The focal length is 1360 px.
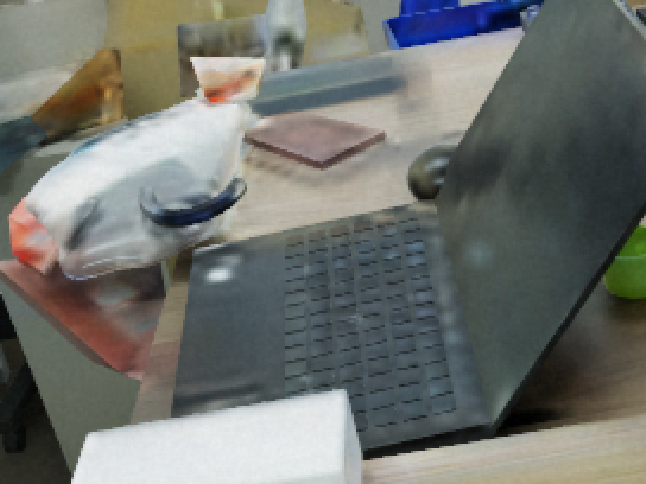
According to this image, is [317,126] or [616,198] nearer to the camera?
[616,198]

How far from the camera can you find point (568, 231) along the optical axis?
2.538 feet

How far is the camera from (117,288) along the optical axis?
111.3cm

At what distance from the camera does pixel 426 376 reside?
837 mm

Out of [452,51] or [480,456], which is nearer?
[480,456]

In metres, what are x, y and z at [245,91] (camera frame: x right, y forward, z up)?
(-0.072, 1.271, 0.141)

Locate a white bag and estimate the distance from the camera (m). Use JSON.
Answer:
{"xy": [172, 195], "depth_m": 1.081}

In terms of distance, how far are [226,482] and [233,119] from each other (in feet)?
2.067

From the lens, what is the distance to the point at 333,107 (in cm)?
132.9

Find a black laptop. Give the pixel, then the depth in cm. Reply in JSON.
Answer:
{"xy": [374, 293], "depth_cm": 94.2}

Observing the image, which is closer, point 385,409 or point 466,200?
point 385,409

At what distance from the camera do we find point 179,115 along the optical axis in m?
1.243

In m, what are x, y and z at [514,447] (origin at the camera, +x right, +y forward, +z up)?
(0.100, 0.712, -0.107)

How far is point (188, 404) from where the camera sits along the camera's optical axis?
866 millimetres

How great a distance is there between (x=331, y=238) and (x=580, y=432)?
0.362 metres

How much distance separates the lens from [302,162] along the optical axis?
1218 mm

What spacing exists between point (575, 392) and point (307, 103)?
0.607 m

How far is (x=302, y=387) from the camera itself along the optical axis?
85.3 centimetres

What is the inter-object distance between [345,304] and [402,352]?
0.083 m
